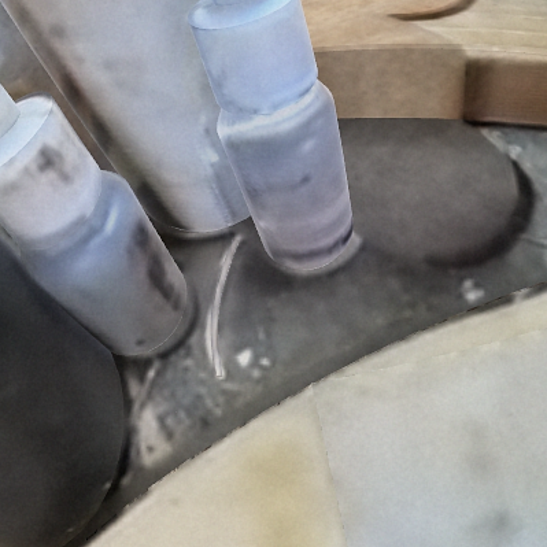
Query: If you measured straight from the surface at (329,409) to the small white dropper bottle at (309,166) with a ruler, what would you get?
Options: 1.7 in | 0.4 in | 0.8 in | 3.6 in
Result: 1.7 in
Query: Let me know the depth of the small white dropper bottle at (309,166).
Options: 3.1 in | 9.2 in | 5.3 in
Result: 3.1 in
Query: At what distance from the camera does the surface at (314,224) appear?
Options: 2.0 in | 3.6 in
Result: 3.6 in
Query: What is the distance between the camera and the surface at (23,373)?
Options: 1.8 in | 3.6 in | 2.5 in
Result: 2.5 in
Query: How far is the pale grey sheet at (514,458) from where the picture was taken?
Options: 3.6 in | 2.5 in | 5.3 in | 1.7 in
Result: 2.5 in
